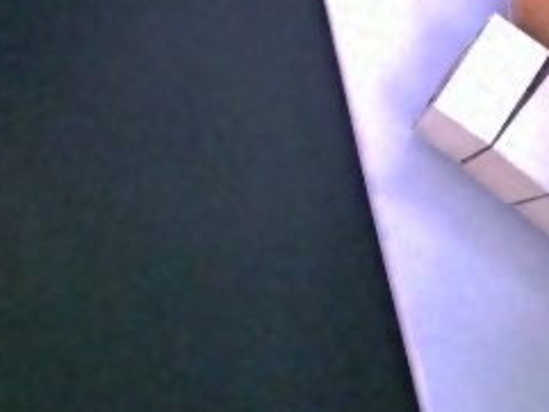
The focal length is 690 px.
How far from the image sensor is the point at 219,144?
0.794ft

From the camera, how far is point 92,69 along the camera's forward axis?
0.802 feet

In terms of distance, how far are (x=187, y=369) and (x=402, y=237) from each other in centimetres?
8.2

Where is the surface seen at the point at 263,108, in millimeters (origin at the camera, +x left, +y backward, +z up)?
(4, -243, 34)

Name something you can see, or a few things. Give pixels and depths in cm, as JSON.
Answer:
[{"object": "white segmented block", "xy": [472, 99], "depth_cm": 19.7}]

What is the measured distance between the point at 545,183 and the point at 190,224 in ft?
0.38

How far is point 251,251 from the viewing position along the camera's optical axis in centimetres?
23.9

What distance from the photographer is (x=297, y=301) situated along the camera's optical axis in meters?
0.24

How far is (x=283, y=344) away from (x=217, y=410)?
0.03 m

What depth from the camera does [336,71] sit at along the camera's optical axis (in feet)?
0.80

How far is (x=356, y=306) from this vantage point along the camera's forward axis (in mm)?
238

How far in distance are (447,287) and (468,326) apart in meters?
0.01

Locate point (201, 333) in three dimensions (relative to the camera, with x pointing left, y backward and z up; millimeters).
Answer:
(23, -238, -41)

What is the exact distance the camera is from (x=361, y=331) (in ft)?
0.78

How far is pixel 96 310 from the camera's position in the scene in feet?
0.78
